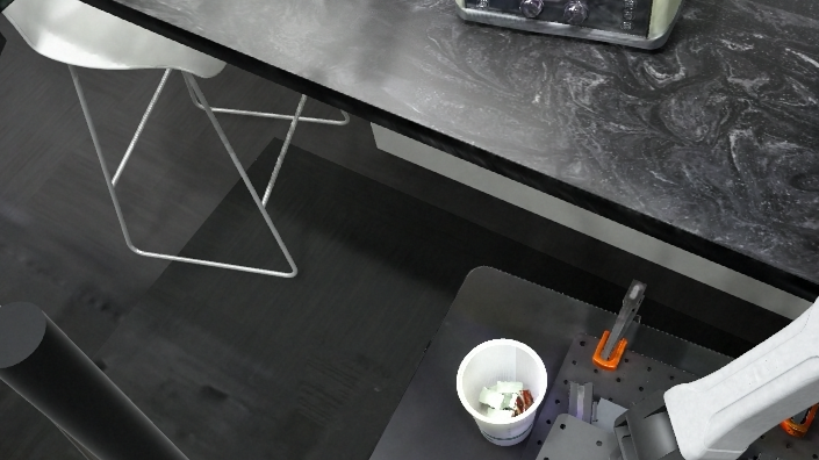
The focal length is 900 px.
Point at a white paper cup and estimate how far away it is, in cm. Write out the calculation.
Pixel: (514, 359)
Edge pixels: (482, 432), (517, 341)
Size in the image = sqrt((517 - 482)^2 + (432 - 341)^2) = 97 px
Real size: about 10.7 cm
Distance from the camera = focal length * real size / size in the image = 900 * 10.7 / 97 = 99.3 cm
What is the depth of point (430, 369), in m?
1.034
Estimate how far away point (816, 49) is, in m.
1.094
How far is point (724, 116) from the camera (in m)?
1.059
